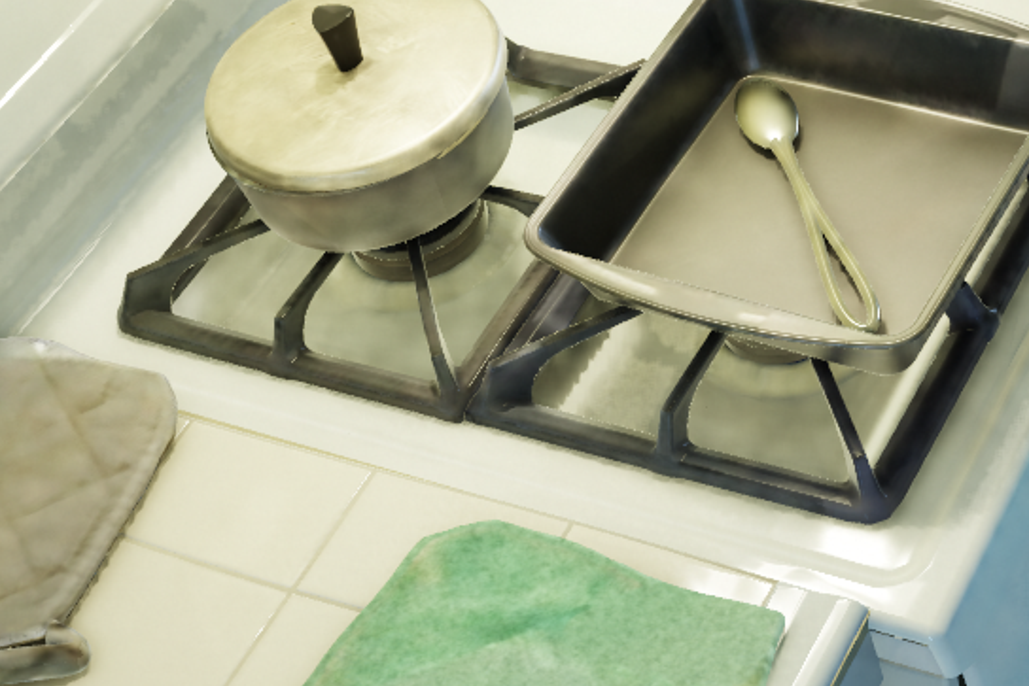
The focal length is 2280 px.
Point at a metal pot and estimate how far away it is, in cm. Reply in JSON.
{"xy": [434, 182], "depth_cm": 117.2}
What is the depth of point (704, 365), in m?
1.11
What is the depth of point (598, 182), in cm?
115.2
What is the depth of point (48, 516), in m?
1.12
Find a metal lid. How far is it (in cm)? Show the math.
Position in the image: (392, 53)
Edge pixels: (208, 131), (502, 33)
Span in pixels = sqrt((502 - 208)**2 + (131 - 33)**2) = 310 px
Actual span ~ 16.0 cm
Distance from the camera = focal length * actual span / span in pixels = 2280 * 16.0 / 310 = 117.7 cm
